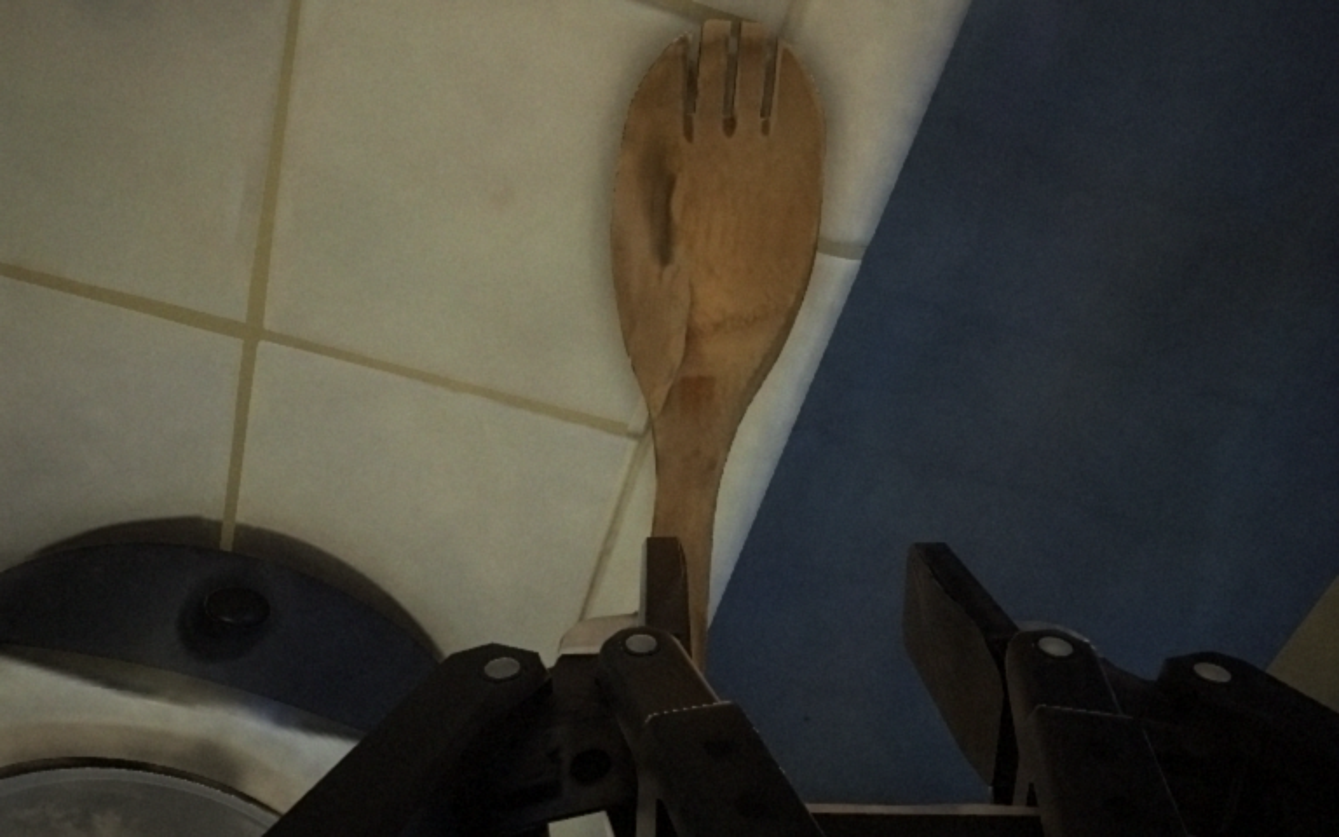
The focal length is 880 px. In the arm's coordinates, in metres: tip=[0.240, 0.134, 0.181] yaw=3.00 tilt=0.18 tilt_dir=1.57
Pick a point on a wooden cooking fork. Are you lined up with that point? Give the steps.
Wooden cooking fork: at (720, 199)
Where the gripper would land: (738, 394)
Gap right in the image ≈ -0.008 m
Gap up in the image ≈ 0.054 m
Image right, in the arm's axes = (cos(yaw), sin(yaw)) = (cos(3.00), sin(3.00)) = (-0.990, 0.141)
Image up, in the arm's axes = (-sin(yaw), cos(yaw)) = (-0.141, -0.990)
Move = gap right * image right + gap up * image up = -0.008 * (-0.990, 0.141) + 0.054 * (-0.141, -0.990) = (0.000, -0.055) m
New position = tip + move = (0.240, 0.134) + (0.000, -0.055) = (0.240, 0.079) m
Distance to move = sqrt(0.000^2 + (-0.055)^2) = 0.055 m
Lined up (within 0.02 m)? 0.055 >= 0.02, so no
